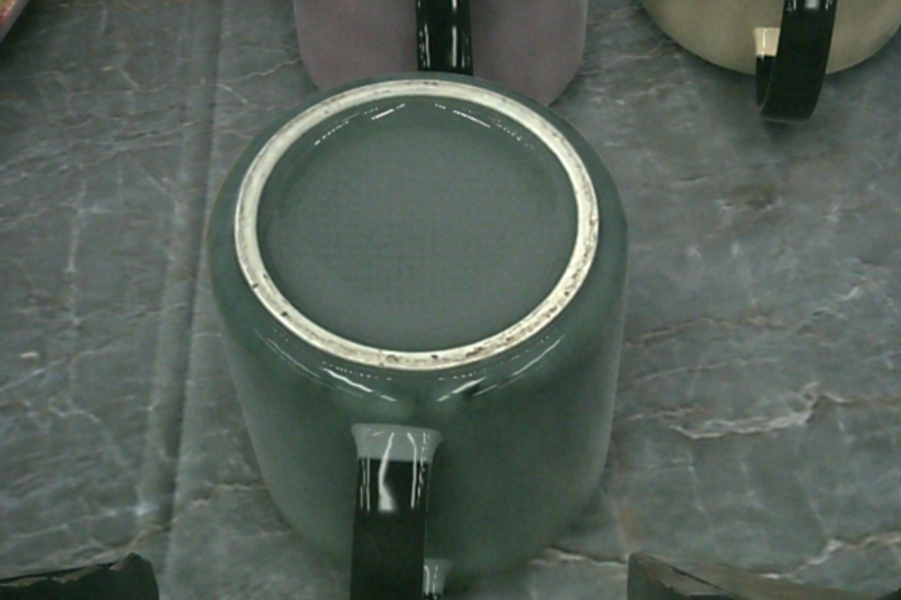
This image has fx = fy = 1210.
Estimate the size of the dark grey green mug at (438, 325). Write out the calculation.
Actual size ≈ 11.5 cm
Opposite edges: (364, 77), (511, 569)
Size in pixels = √((511 − 364)² + (569 − 77)²) = 513 px
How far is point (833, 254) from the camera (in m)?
0.34
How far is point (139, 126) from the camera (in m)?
0.36
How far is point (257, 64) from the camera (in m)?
0.37
